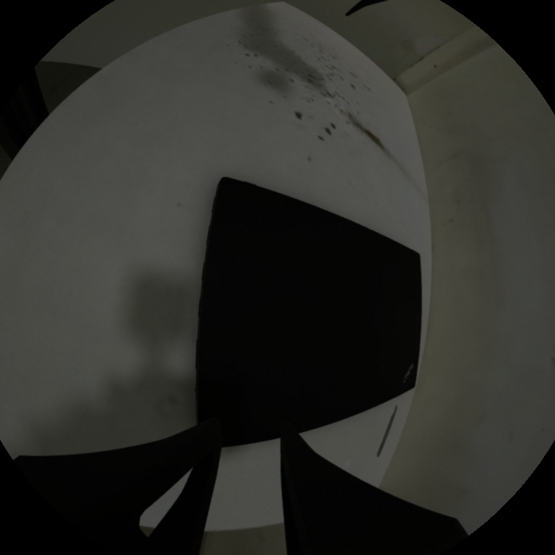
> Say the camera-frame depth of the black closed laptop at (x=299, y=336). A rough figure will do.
17 cm
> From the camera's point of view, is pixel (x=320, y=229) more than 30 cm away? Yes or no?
No
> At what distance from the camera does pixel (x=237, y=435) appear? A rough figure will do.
14 cm
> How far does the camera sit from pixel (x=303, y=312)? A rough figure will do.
18 cm
